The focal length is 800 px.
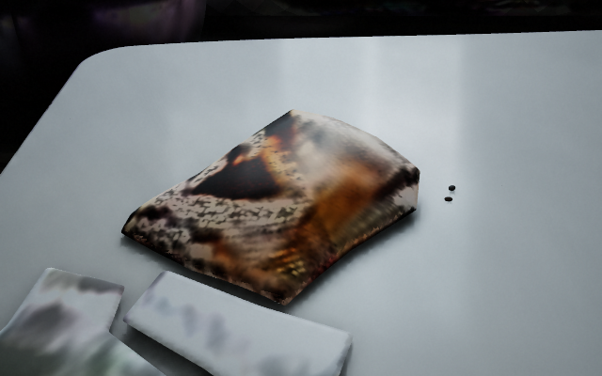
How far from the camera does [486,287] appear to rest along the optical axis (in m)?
0.47

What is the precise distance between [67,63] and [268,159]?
0.62 m

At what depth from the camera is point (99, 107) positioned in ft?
2.26

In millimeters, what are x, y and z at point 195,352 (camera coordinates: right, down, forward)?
(-55, 86, 419)

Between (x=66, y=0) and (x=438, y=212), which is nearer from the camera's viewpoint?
(x=438, y=212)

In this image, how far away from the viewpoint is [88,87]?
2.376 ft

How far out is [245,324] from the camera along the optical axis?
43.9 centimetres

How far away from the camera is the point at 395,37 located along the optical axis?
0.79m

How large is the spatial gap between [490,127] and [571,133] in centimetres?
6.1

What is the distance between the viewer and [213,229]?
49.5cm

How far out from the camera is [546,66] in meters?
0.72

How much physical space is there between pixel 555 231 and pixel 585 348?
105mm

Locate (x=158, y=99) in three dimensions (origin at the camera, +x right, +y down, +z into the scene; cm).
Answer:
(-12.4, -7.7, 69.8)

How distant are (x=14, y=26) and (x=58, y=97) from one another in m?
0.43

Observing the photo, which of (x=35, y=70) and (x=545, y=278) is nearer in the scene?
(x=545, y=278)

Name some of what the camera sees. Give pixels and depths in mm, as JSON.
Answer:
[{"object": "white packet", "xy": [273, 341], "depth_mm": 426}, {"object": "patterned packet", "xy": [295, 227], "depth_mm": 490}]

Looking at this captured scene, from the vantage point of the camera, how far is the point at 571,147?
1.958 feet

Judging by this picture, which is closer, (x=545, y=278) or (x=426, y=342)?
(x=426, y=342)
